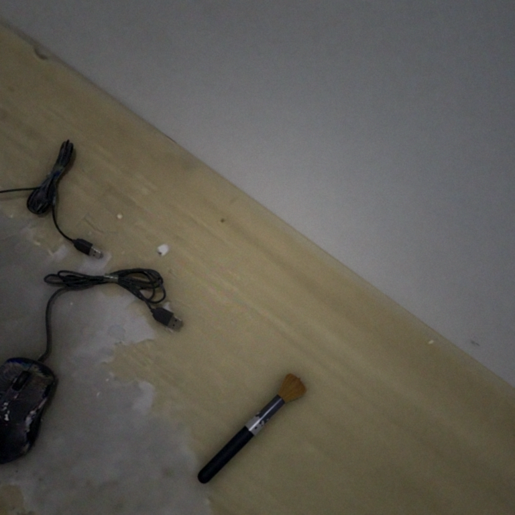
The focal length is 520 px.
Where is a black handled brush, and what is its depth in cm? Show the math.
Position in the image: (293, 390)
Edge pixels: (197, 473), (300, 379)
Span in the image = √((300 − 197)² + (473 − 379)²) = 139 px
Actual span ≈ 13.7 cm
Depth = focal length × actual span / span in the image = 520 × 13.7 / 139 = 51.3 cm
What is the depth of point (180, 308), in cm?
56.4
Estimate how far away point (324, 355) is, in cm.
56.8
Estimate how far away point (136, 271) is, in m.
0.548
